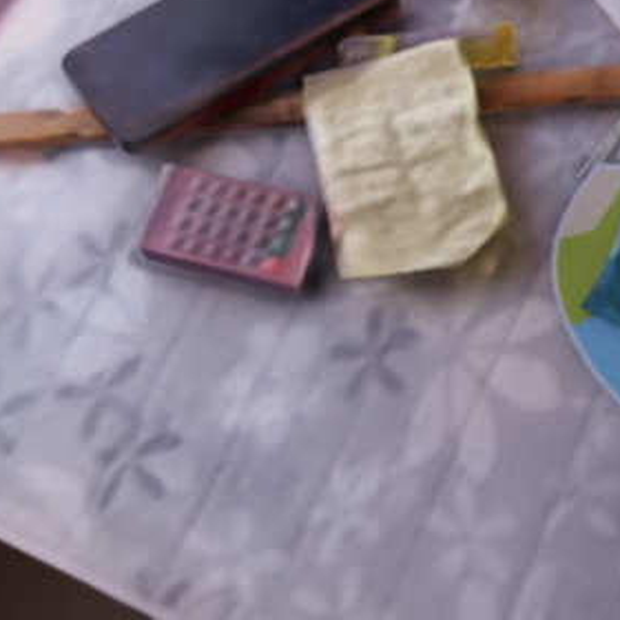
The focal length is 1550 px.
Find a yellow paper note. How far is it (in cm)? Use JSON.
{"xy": [386, 171], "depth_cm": 71.6}
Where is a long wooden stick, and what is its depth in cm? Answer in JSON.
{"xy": [592, 76], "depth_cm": 73.8}
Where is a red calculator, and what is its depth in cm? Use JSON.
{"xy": [224, 238], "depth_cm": 71.9}
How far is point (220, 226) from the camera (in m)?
0.723
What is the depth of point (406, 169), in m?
0.715
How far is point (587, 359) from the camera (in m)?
0.670
